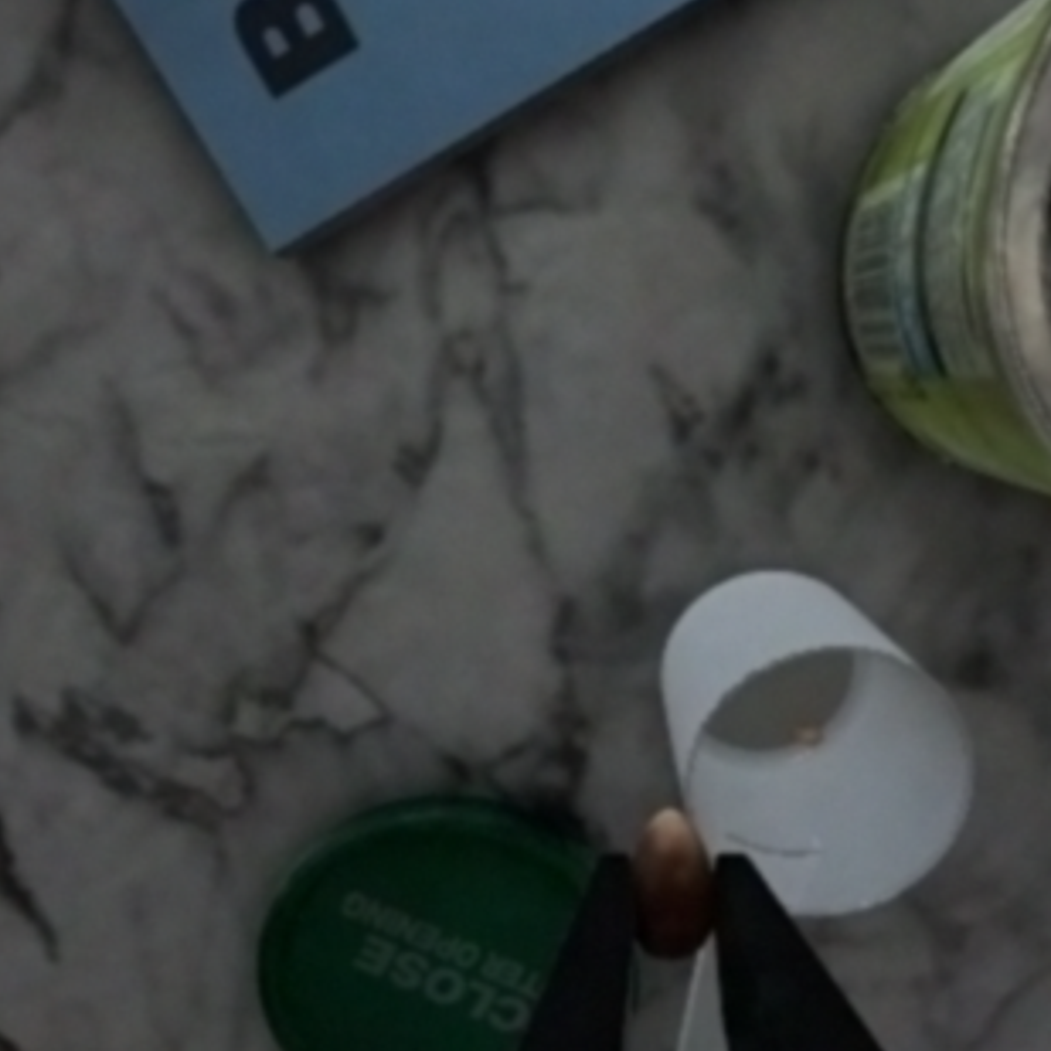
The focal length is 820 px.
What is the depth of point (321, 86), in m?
0.141
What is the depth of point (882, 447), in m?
0.165
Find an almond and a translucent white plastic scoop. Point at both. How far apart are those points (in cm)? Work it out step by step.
Almond: at (685, 920), depth ≈ 10.9 cm
Translucent white plastic scoop: at (719, 692), depth ≈ 12.7 cm
Offset across the image ≈ 2.8 cm
Depth offset = 12.7 − 10.9 = 1.8 cm
Total distance = √(offset across the image² + depth offset²) = √(2.8² + 1.8²) = 3.3 cm
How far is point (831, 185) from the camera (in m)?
0.153
